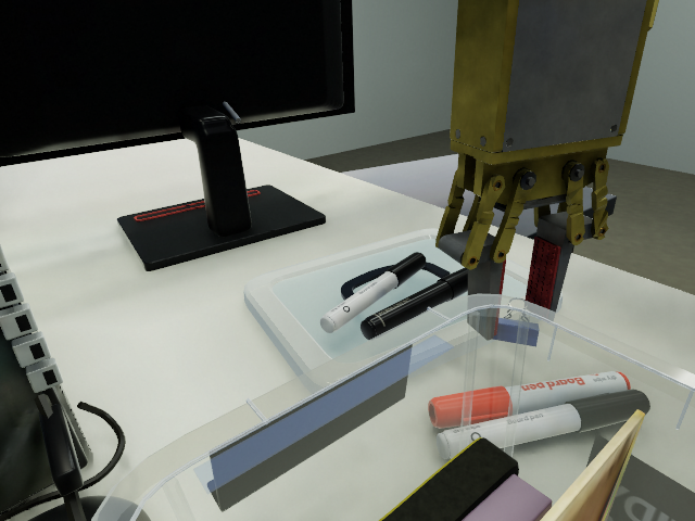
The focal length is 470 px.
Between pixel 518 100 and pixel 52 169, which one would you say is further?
pixel 52 169

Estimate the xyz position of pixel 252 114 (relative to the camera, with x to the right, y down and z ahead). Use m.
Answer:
(-0.120, -0.184, 0.595)

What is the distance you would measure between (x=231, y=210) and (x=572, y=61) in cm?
40.0

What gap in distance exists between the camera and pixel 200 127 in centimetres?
50.6

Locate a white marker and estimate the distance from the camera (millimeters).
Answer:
(389,279), 408 millimeters

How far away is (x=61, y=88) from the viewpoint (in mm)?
472

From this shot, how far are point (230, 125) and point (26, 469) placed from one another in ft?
1.24

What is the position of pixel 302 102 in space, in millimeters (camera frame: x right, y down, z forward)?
(-60, -209, 625)

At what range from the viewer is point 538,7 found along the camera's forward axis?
0.22 m

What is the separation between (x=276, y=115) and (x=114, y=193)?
317mm

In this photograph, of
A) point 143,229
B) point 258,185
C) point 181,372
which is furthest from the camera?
point 258,185

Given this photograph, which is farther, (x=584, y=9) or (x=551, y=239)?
(x=551, y=239)

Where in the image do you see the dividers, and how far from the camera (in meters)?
[609,470], 0.159 meters

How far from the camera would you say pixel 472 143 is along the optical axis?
0.25 m

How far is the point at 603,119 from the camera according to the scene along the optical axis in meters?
0.26

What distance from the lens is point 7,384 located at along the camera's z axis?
0.766 ft

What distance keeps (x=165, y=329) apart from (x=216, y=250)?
15.0cm

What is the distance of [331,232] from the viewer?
1.911ft

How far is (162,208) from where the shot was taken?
0.65 meters
